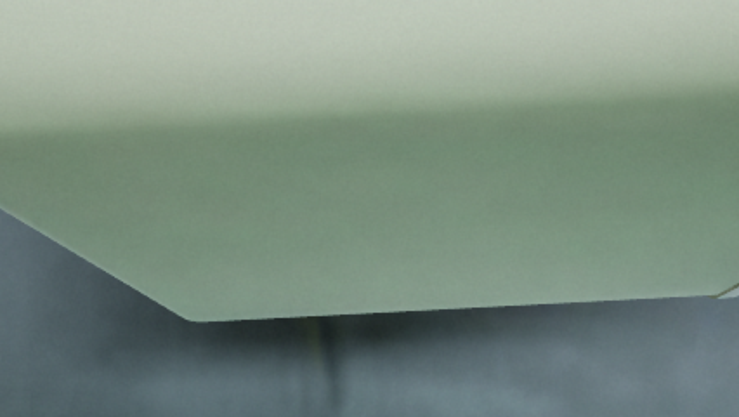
[request] Which sits further from the lens, point (94, 393) or point (694, 230)? Tell me briefly.
[reply] Point (94, 393) is more distant.
[request] Please determine how far apart point (295, 73) and point (294, 230) are. Answer in centimetres. A rough figure will do. Tell me briefly.
[reply] I get 3 cm.
[request] What distance separates point (98, 395) from the camera? Answer in centimetres. A rough figure will do. Tell me briefly.
[reply] It's about 23 cm away.
[request] hey which is further back, point (460, 409) or point (295, 73)
Tell me briefly.
[reply] Point (460, 409), it's more distant.
